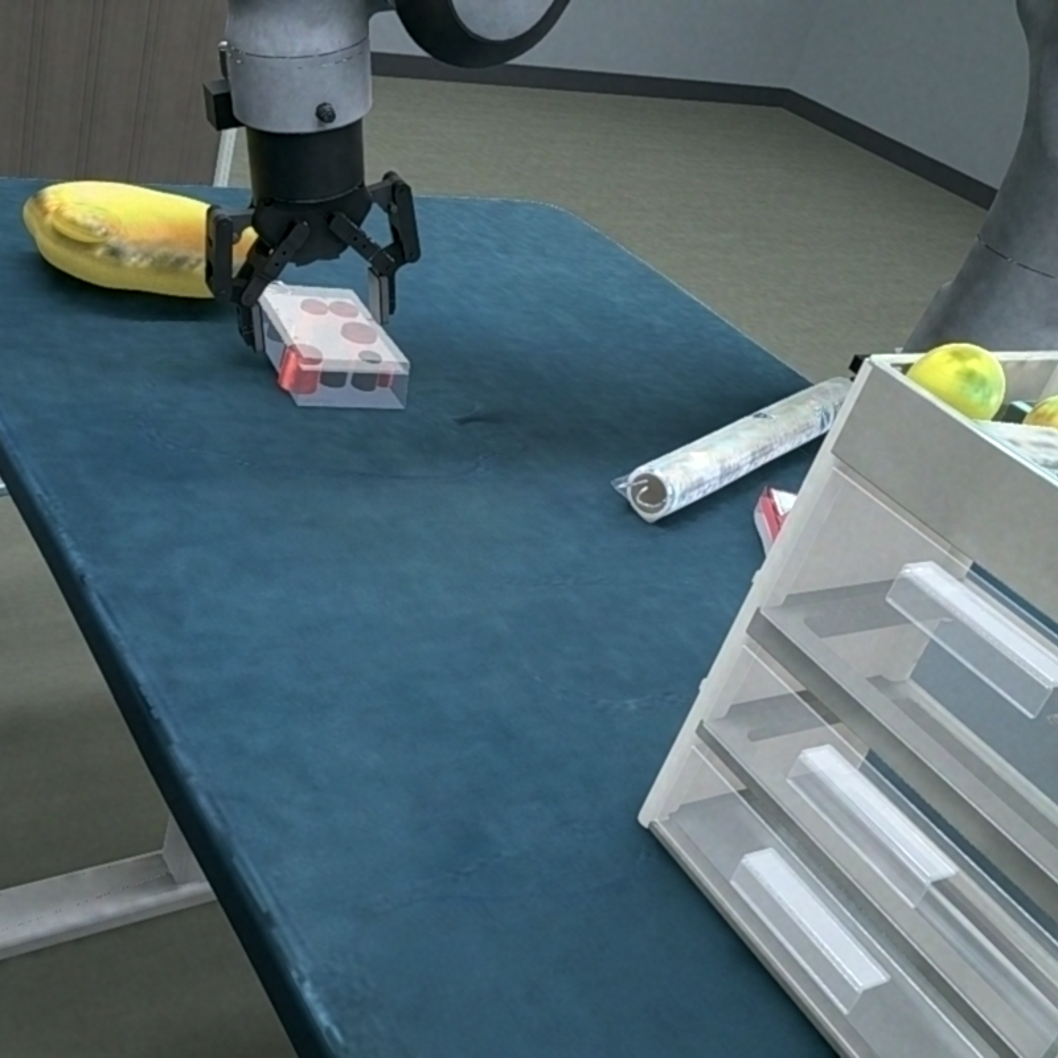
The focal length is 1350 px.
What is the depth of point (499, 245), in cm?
127.0
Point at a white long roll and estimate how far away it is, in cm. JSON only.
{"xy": [765, 441], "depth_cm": 95.6}
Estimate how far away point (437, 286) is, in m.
1.149
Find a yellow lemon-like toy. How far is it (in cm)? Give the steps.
Position in the image: (970, 373)
Opposite edges: (928, 352), (1002, 401)
Span in the image = sqrt((1002 - 928)^2 + (401 - 352)^2) = 89 px
Physical span: about 3.3 cm
Distance = focal length * physical span / span in the image = 1350 * 3.3 / 89 = 50.1 cm
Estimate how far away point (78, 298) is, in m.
0.975
